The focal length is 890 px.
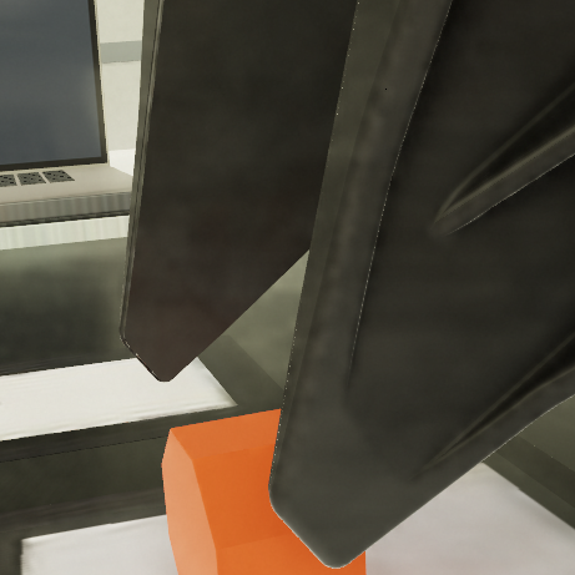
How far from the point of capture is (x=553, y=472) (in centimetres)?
17.2

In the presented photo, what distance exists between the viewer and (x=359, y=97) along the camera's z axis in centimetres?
7.8

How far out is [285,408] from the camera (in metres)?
0.086

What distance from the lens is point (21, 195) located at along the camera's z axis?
21.09 inches

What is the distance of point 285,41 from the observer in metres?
0.150

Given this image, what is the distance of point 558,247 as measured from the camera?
90 millimetres

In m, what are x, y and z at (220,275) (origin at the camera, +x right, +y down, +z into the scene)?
(-0.012, -0.002, 0.151)

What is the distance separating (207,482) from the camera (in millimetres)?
110

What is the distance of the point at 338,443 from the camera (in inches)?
3.40

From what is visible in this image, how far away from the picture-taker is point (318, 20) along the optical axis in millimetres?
152

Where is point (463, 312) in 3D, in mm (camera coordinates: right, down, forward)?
(17, 3, 88)

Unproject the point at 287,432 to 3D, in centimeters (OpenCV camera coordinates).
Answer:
(0.0, 1.4, 8.5)
